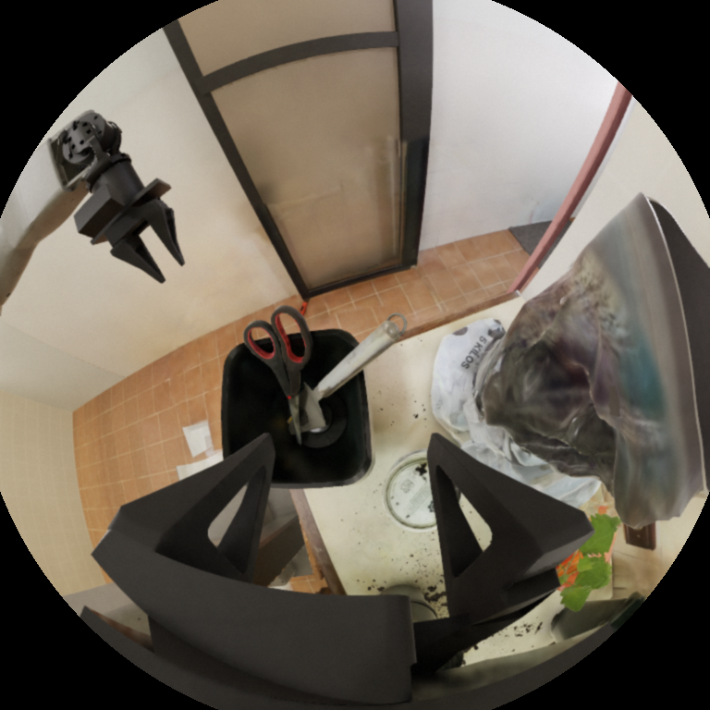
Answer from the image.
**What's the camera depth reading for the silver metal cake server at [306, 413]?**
~0.348 metres

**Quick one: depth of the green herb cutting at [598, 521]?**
~0.143 metres

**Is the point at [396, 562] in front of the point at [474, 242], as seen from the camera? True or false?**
True

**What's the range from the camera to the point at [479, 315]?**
~0.433 metres

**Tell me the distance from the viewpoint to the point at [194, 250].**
~0.984 metres

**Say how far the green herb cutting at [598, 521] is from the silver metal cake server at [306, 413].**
~0.386 metres

